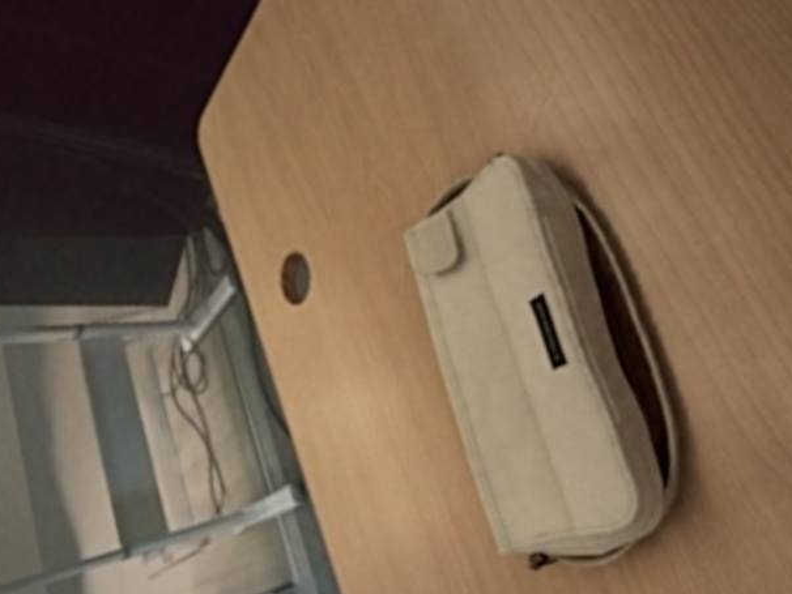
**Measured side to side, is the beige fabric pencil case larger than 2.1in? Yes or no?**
yes

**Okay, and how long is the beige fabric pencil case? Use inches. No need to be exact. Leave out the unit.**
9

